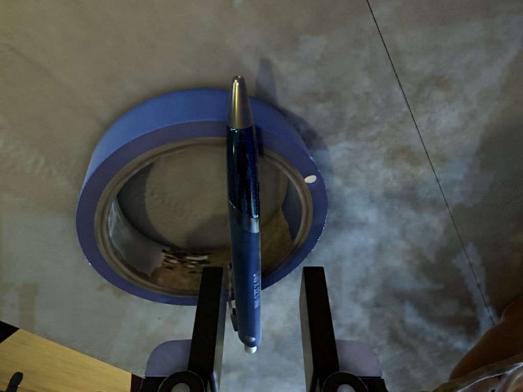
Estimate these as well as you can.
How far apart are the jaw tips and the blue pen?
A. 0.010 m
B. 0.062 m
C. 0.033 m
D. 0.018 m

C. 0.033 m

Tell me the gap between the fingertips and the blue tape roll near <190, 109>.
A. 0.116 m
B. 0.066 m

B. 0.066 m

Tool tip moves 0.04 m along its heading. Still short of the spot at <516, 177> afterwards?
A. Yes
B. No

A. Yes

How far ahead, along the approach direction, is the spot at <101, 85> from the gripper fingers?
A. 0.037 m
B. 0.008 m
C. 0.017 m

A. 0.037 m

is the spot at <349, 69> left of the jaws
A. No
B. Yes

A. No

